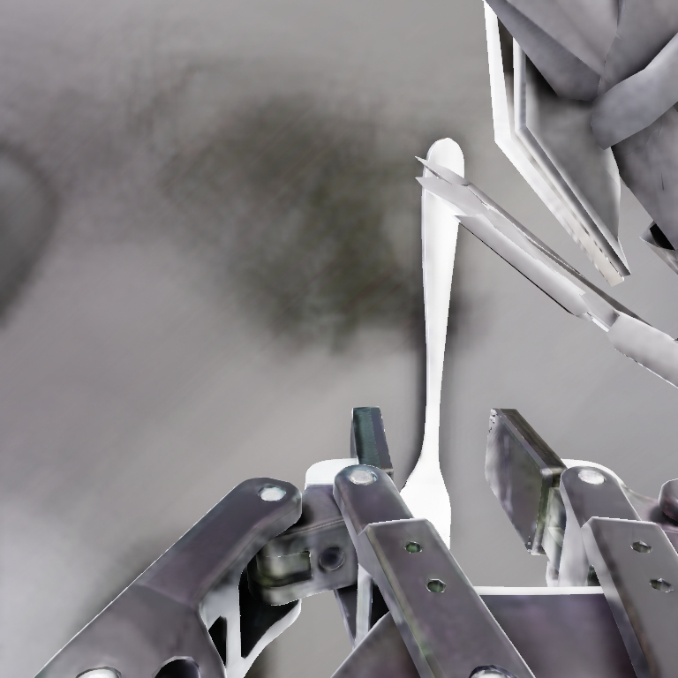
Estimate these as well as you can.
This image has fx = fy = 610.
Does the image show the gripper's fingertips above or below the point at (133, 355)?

In the image, the gripper's fingertips are below the point at (133, 355).

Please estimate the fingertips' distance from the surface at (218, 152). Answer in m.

Around 0.114m, I'd say.

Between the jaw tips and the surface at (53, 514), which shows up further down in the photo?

The surface at (53, 514) is further down in the photo.

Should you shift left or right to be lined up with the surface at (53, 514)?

Left, no doubt.

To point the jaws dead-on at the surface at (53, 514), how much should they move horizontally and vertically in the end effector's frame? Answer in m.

Shift 0.132m left and 0.053m down.

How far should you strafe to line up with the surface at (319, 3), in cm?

Looks like 3.0cm left.

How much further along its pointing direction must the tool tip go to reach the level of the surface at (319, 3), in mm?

Approximately 56mm.

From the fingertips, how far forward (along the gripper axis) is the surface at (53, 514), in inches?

Roughly 2.0in ahead of the tips.

